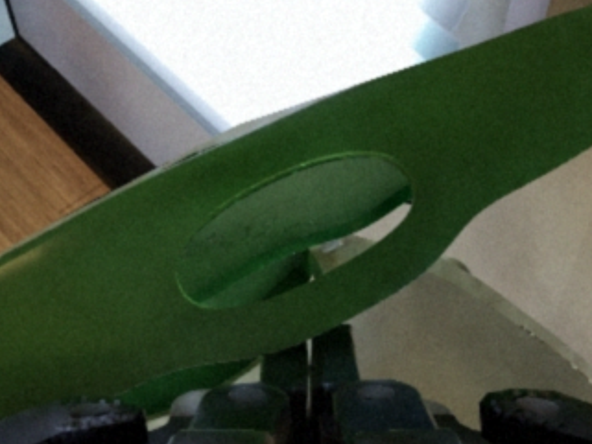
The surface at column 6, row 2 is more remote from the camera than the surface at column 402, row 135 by 167.6cm.
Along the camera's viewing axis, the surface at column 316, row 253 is 39.8cm out.
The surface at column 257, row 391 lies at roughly 14.6cm from the camera.
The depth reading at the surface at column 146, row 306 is 17.5cm.
